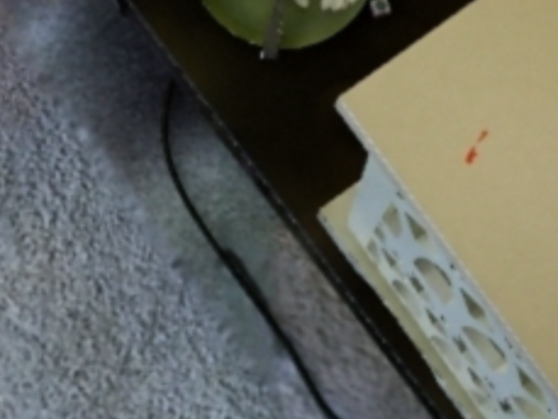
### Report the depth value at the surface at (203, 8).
about 1.6 metres

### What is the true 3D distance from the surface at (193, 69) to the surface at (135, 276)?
about 0.4 metres

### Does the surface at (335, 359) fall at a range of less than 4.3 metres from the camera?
yes

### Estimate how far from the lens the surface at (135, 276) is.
about 2.0 metres

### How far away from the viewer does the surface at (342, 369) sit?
about 1.9 metres

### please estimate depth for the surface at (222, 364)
about 1.9 metres

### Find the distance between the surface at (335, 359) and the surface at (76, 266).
about 0.3 metres

